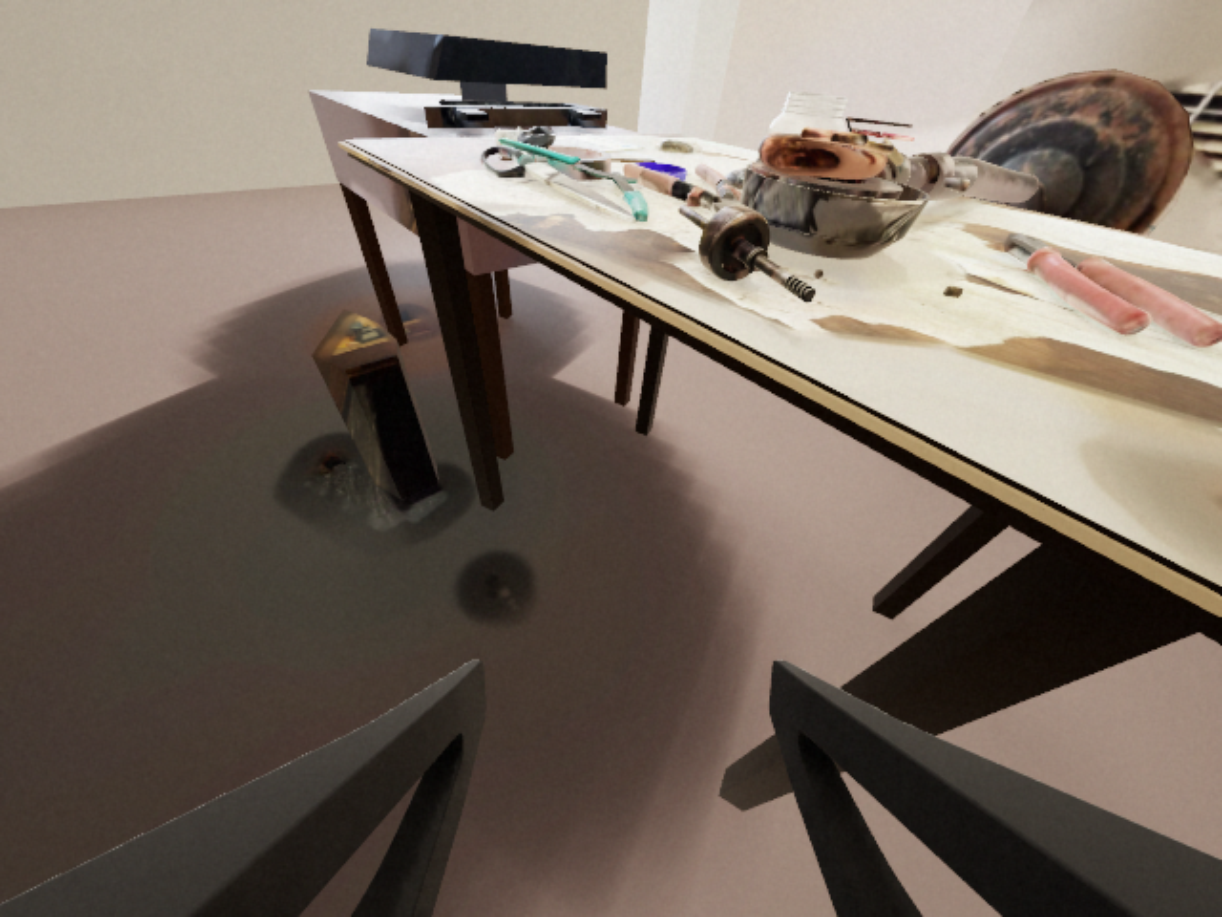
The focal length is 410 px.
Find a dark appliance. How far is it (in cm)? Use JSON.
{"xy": [489, 79], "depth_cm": 85.2}
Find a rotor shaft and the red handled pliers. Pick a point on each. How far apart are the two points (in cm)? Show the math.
Rotor shaft: pixel (741, 228), depth: about 28.8 cm
Red handled pliers: pixel (1098, 277), depth: about 35.6 cm
Gap across the image: about 33.0 cm
Depth gap = 35.6 - 28.8 = 6.8 cm
Distance = sqrt(gap across the image^2 + depth gap^2) = sqrt(33.0^2 + 6.8^2) = 33.7 cm
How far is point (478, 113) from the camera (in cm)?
77.9
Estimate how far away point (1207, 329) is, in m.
0.278
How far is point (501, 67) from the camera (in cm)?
84.4
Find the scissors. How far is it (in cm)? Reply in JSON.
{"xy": [577, 188], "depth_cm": 44.3}
